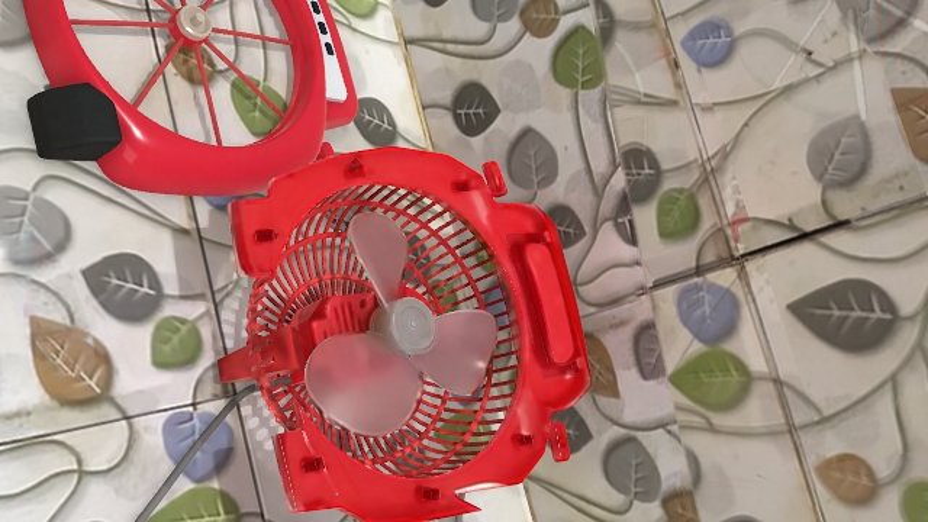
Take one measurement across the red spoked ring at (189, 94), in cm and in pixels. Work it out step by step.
True size ≈ 13.9 cm
Edges: (189, 5), (189, 195)
Size in pixels = 195 - 5 = 190 px
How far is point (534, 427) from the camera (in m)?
0.658
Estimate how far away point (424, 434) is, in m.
0.675
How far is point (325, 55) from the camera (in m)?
0.730
